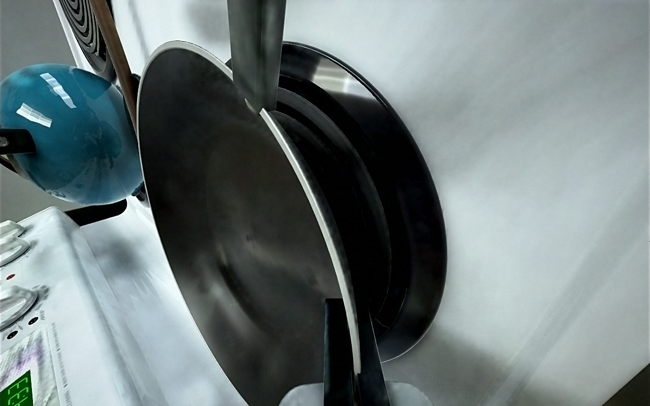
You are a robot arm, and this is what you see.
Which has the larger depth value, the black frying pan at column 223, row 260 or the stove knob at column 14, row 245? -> stove knob
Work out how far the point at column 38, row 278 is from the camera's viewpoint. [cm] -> 30.3
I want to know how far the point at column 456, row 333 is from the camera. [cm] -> 11.3
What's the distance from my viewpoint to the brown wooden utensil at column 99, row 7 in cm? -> 20.0
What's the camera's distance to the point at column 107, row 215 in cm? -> 78.5
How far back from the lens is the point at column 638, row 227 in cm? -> 6.3
